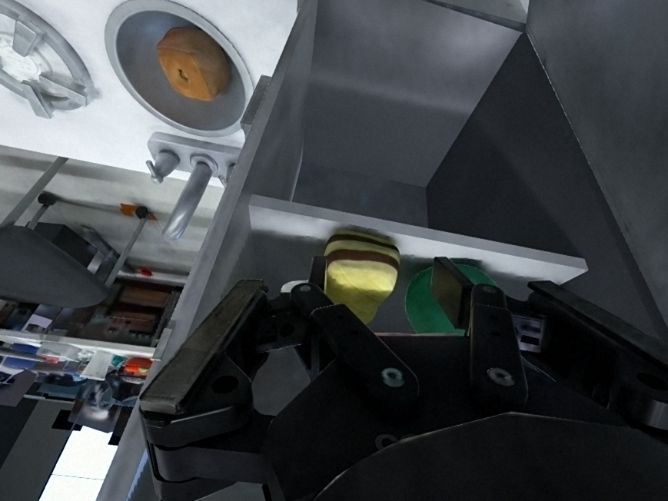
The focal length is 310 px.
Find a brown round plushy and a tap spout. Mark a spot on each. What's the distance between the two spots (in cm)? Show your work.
Brown round plushy: at (185, 61), depth ≈ 35.2 cm
Tap spout: at (178, 216), depth ≈ 33.2 cm
Difference in the image plane ≈ 17.7 cm
Depth difference = 35.2 - 33.2 = 2.0 cm
Total distance = sqrt(difference in the image plane^2 + depth difference^2) = sqrt(17.7^2 + 2.0^2) = 17.8 cm
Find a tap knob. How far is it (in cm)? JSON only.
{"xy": [161, 170], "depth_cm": 43.2}
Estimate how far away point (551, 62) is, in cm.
29.1
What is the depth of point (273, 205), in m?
0.20
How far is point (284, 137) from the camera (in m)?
0.30
